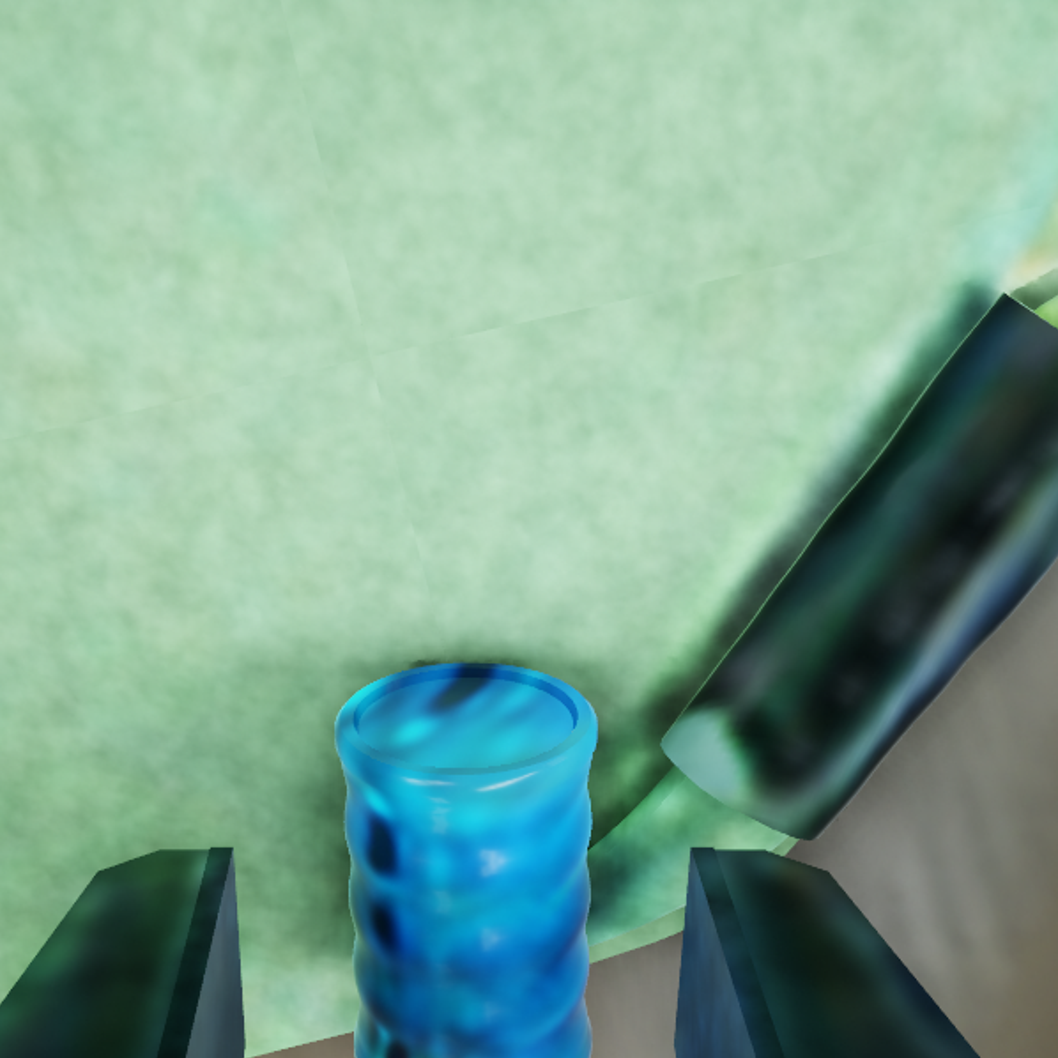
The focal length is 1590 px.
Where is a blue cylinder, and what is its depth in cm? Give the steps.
Pixel: (476, 1025)
Endpoints: (348, 894), (590, 894)
Size in the image = 590 - 348 = 242 px
Actual size ~ 2.1 cm
Distance = focal length * actual size / size in the image = 1590 * 2.1 / 242 = 13.8 cm
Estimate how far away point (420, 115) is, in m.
0.125
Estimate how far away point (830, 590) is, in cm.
13.5
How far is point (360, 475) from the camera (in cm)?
13.8
